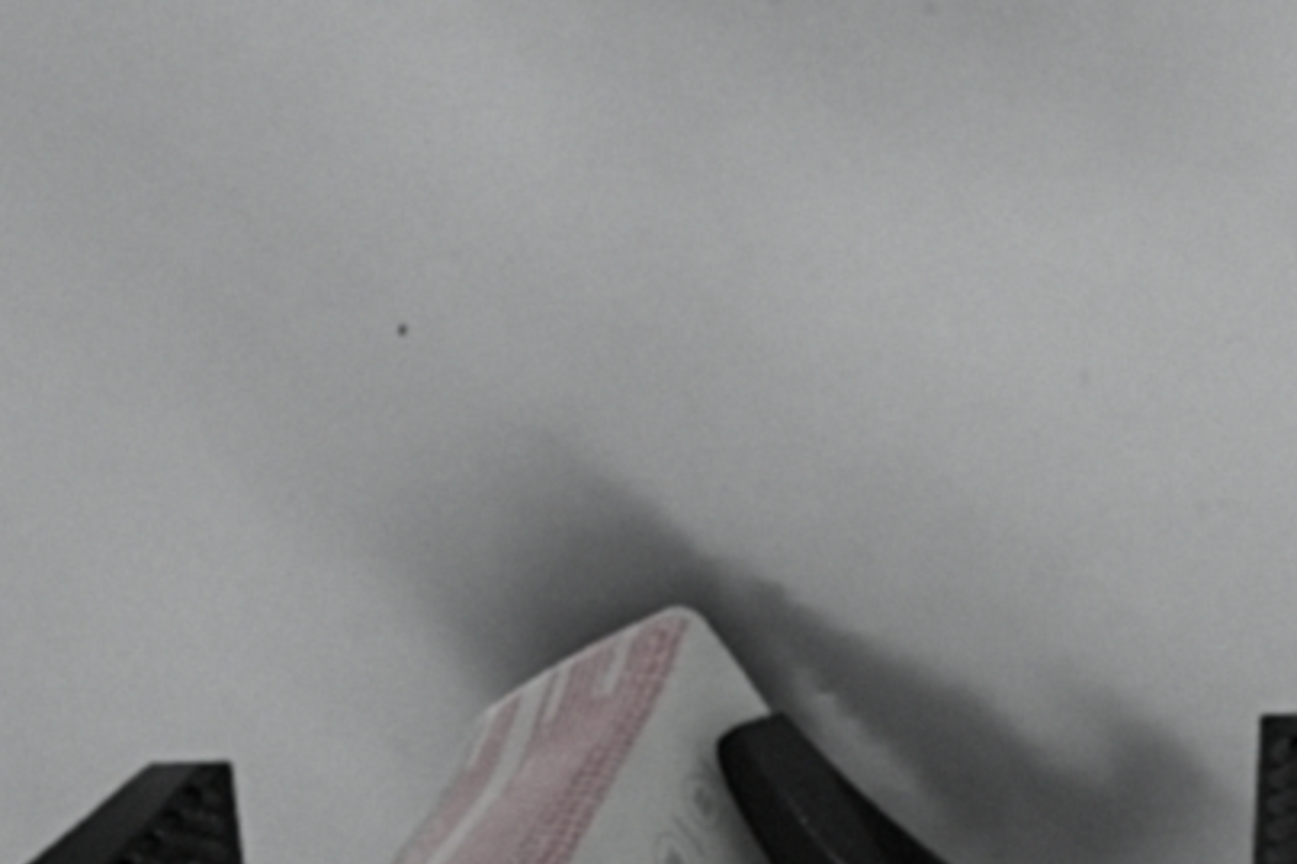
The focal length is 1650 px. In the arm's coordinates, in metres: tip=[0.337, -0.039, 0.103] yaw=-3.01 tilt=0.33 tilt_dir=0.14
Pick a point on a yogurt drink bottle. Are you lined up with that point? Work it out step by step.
Yogurt drink bottle: at (627, 862)
Where the gripper would land: (1107, 196)
Offset right in the image ~ -0.059 m
Offset up in the image ~ -0.084 m
Image right, in the arm's axes = (cos(yaw), sin(yaw)) = (cos(-3.01), sin(-3.01)) = (-0.991, -0.131)
Image up, in the arm's axes = (-sin(yaw), cos(yaw)) = (0.131, -0.991)
Move = offset right * image right + offset up * image up = -0.059 * (-0.991, -0.131) + (-0.084) * (0.131, -0.991) = (0.047, 0.091) m
Goal = tip + move = (0.337, -0.039) + (0.047, 0.091) = (0.384, 0.052) m
Distance to move = sqrt(0.047**2 + 0.091**2) = 0.102 m
Lined up (within 0.02 m)? 0.102 >= 0.02, so no
